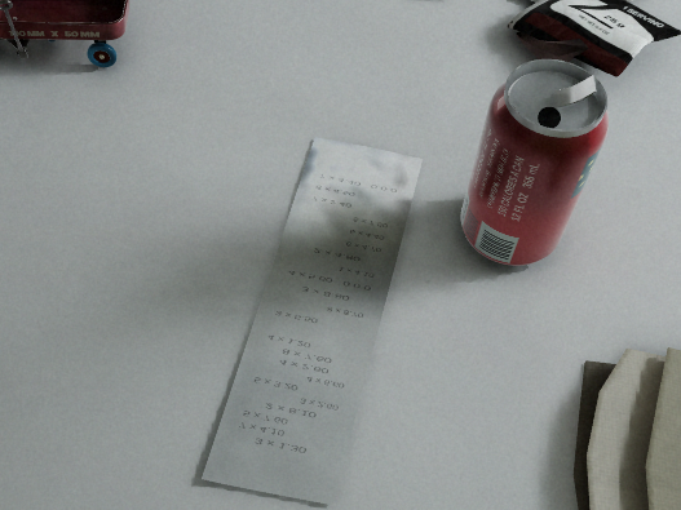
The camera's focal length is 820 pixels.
Is the red toy wagon near (23, 7) less than 40 inches away from where the picture was taken? Format: JSON
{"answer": true}
I'd like the distance from the camera to the dark packet near (610, 26). (Unit: inches) Format: JSON
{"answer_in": 24}
Find the distance between the white paper strip near (330, 345) and the camera. (Unit: inches) Format: JSON
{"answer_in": 19}
Which is closer to the camera if you compare the point at (182, 151) and the red soda can near (545, 162)? Format: JSON
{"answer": "red soda can near (545, 162)"}
